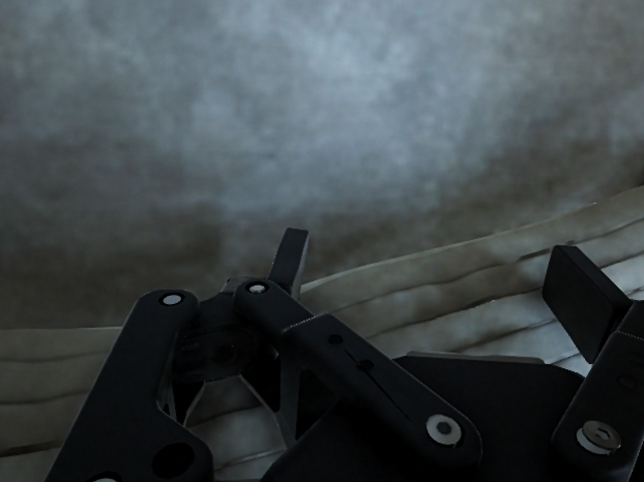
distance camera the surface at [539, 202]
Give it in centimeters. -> 26.1 cm.
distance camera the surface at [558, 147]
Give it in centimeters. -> 22.7 cm.
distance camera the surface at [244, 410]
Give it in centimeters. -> 13.0 cm.
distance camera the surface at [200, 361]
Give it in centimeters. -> 11.4 cm.
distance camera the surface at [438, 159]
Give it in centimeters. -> 20.6 cm.
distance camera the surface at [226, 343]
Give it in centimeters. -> 11.3 cm.
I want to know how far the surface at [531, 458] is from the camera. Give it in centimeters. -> 7.5 cm.
